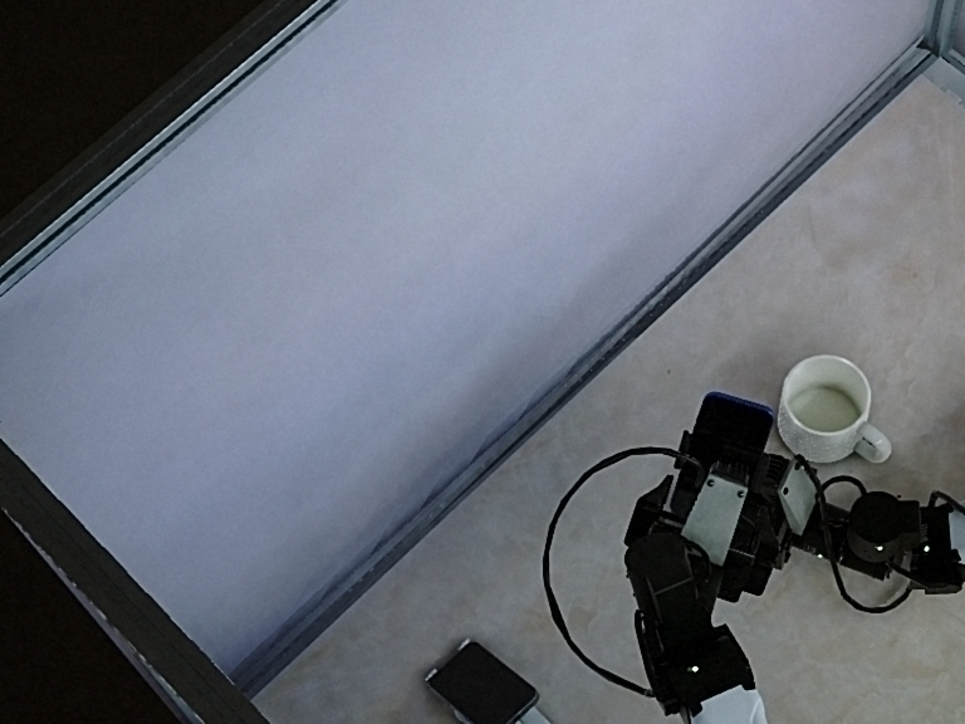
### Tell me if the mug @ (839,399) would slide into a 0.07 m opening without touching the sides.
no

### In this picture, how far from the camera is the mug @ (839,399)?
Around 2.42 m.

